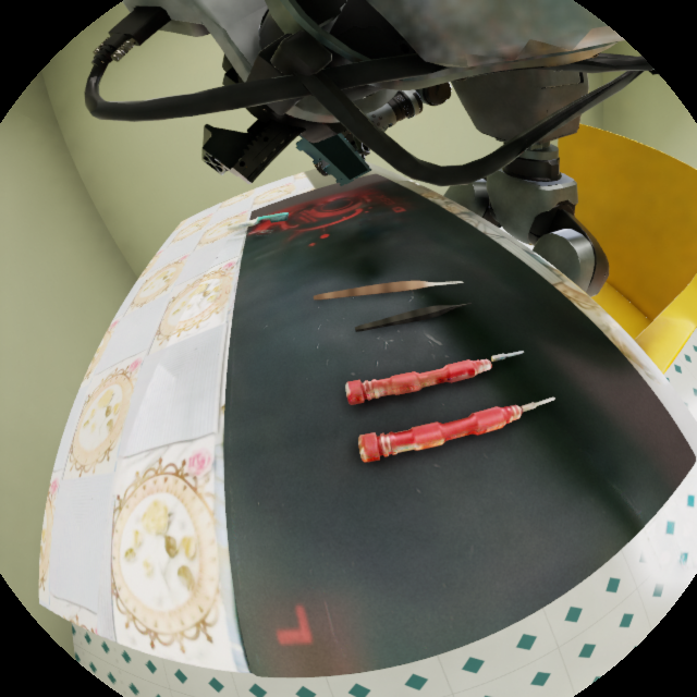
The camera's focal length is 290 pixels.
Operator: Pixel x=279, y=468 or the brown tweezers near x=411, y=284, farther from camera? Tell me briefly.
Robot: the brown tweezers near x=411, y=284
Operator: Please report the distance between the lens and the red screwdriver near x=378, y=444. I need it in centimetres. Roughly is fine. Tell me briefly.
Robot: The red screwdriver near x=378, y=444 sits about 15 cm away.
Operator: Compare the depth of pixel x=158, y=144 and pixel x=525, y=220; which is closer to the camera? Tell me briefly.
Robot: Pixel x=525, y=220 is the nearer one.
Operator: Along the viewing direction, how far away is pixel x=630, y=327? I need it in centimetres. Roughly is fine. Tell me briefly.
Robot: Somewhere near 46 cm.
